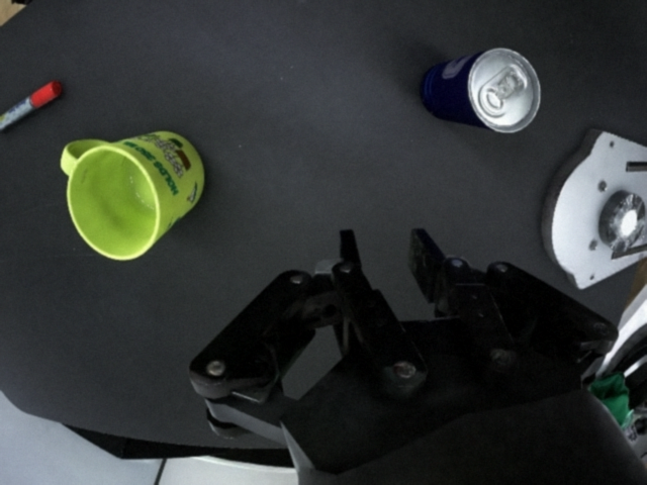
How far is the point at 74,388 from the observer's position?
432mm

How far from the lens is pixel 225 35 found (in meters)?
0.237

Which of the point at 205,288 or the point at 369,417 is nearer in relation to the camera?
the point at 369,417

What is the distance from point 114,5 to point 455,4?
31.5 centimetres

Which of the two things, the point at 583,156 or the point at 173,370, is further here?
the point at 173,370

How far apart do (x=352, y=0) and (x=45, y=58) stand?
323 millimetres

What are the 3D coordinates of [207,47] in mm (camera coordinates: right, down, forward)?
(-100, -168, 241)

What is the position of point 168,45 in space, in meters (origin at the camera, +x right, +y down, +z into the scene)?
(-0.138, -0.175, 0.238)

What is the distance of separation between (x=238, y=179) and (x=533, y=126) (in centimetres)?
28.7

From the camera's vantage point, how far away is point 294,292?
0.366 feet

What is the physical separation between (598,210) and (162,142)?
434 millimetres

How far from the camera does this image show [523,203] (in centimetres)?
29.6

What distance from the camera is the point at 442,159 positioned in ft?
0.921

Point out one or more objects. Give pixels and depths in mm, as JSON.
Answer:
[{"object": "yellow green mug", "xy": [125, 181], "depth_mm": 275}, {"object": "blue can", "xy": [448, 90], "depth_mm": 191}]

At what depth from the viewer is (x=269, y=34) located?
0.780 ft

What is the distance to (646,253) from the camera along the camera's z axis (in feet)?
0.972

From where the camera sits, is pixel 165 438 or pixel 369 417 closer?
pixel 369 417

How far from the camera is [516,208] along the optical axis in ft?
0.979
